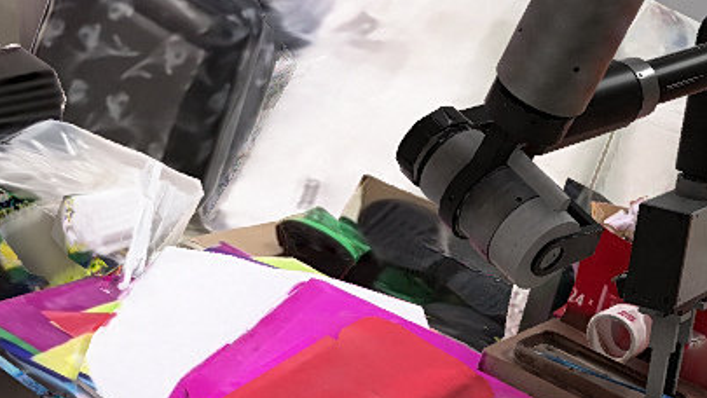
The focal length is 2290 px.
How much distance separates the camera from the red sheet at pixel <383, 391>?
7.5 ft
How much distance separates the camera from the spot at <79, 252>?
8.0 ft
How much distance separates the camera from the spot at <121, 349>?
7.3 ft
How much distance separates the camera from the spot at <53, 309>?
7.6 ft
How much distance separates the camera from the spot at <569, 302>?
6.8 ft
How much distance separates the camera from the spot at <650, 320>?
6.6 ft
